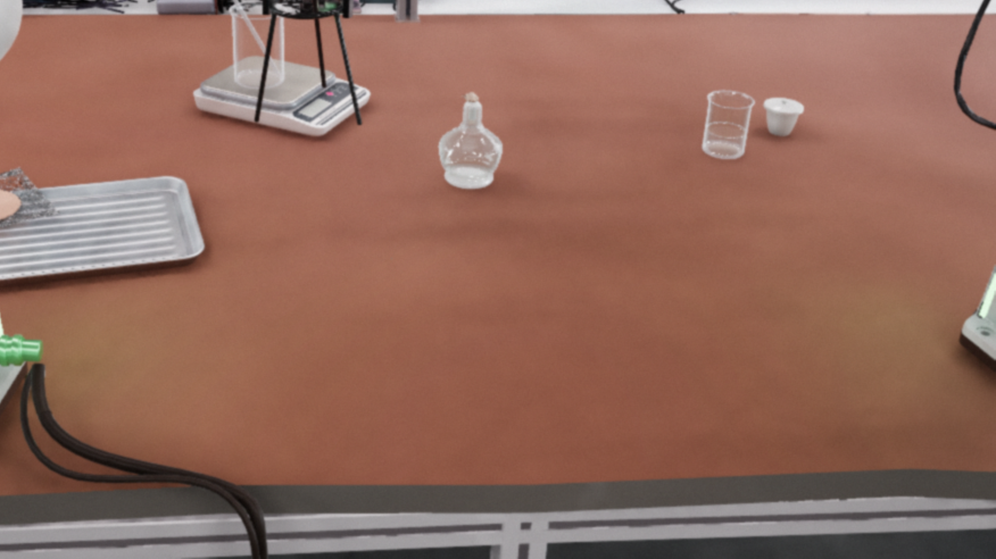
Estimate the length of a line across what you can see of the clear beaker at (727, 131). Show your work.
Physical size: about 8.9 cm
Endpoints: (725, 158), (731, 91)
Apparent size = sqrt((731 - 725)^2 + (158 - 91)^2) = 67 px
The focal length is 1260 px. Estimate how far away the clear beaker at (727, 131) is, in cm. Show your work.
Depth = focal length * physical size / apparent size = 1260 * 8.9 / 67 = 167.4 cm
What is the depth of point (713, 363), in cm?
118.3
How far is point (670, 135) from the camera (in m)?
1.651
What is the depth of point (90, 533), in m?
1.010
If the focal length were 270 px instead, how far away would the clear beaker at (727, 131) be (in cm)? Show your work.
Depth = focal length * physical size / apparent size = 270 * 8.9 / 67 = 35.9 cm
